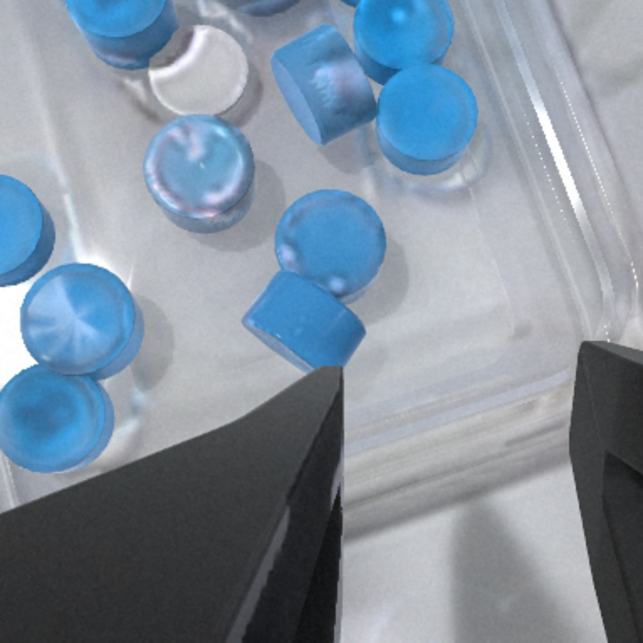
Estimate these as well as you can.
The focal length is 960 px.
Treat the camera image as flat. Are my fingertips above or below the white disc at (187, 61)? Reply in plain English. In the camera image, the fingertips are below the white disc at (187, 61).
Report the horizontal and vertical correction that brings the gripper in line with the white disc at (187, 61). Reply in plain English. Aiming the tool tip at the white disc at (187, 61) without moving forward requires 44 millimeters left and 22 millimeters up.
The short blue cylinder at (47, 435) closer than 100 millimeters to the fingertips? Yes
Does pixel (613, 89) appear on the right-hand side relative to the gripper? Yes
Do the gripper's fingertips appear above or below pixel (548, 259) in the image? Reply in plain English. The gripper's fingertips appear below pixel (548, 259) in the image.
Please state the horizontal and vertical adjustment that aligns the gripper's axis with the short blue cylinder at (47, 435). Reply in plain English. To line the gripper up with the short blue cylinder at (47, 435) in its own frame, it should move 64 millimeters left and 31 millimeters down.
